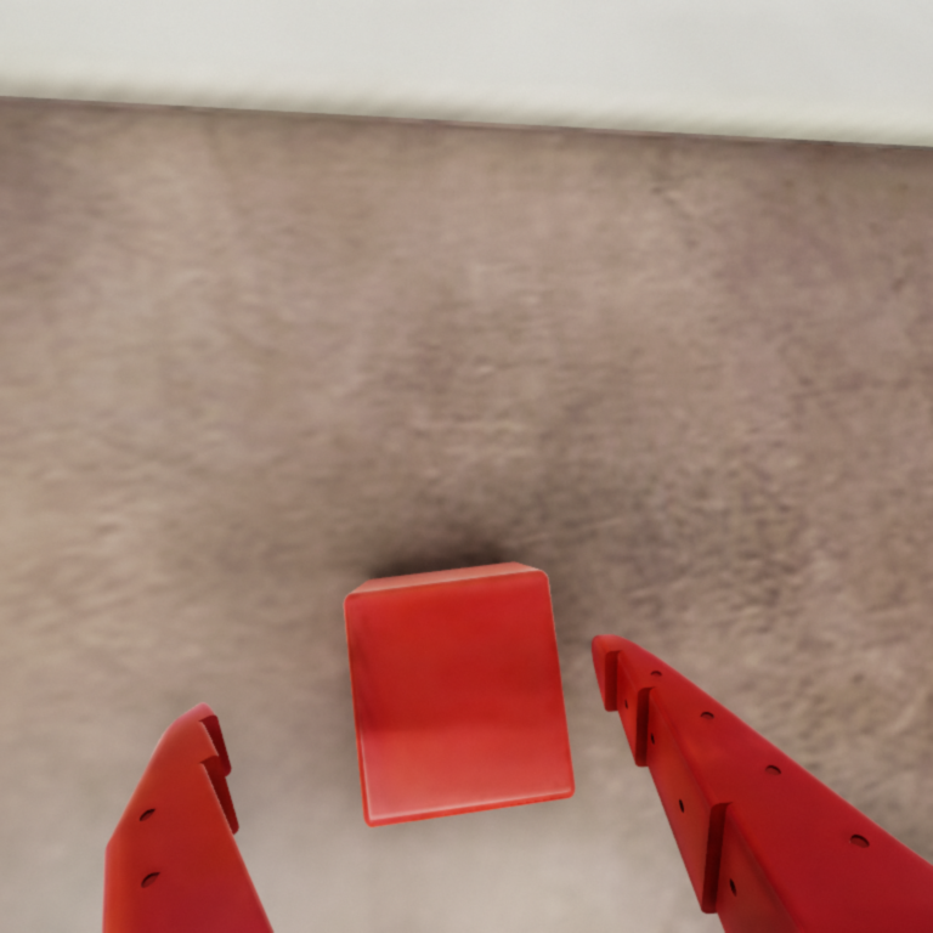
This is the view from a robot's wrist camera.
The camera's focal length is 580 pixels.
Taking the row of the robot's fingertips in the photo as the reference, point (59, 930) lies below it.
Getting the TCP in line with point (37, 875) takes 10 cm left and 6 cm down.
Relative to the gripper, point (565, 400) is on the right.
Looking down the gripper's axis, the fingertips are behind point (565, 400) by 5 cm.
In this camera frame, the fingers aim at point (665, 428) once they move up.
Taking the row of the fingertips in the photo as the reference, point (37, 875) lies below it.
